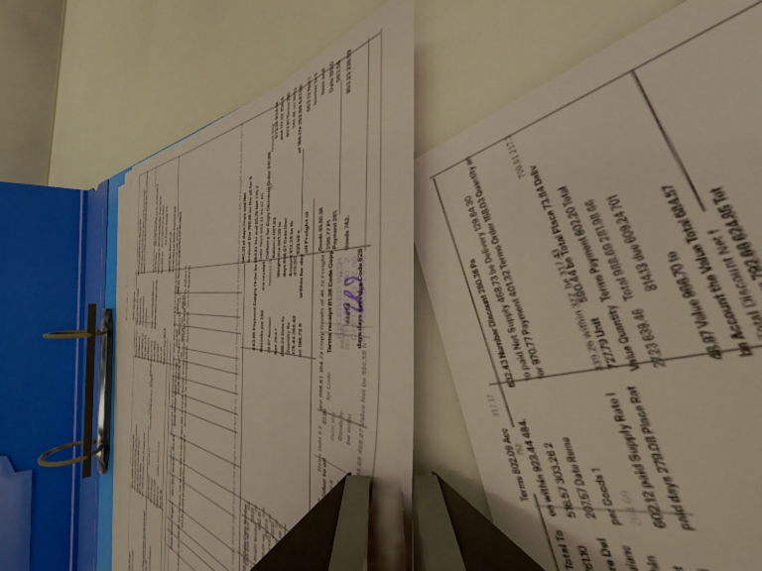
Prompt: whats the distance gripper tips -> the white printed form at pixel [127, 241]
Response: 23.3 centimetres.

Prompt: What lateral offset do the fingertips have to make up to be aligned with the white printed sheet at pixel [120, 222]?
Response: Left: 18.7 centimetres.

Prompt: Figure out if the end effector must move up or down in its own image frame to point at the white printed sheet at pixel [120, 222].
Response: Up.

Prompt: How much farther forward along the approach axis is the white printed sheet at pixel [120, 222] than the fingertips?
Response: 12.9 centimetres.

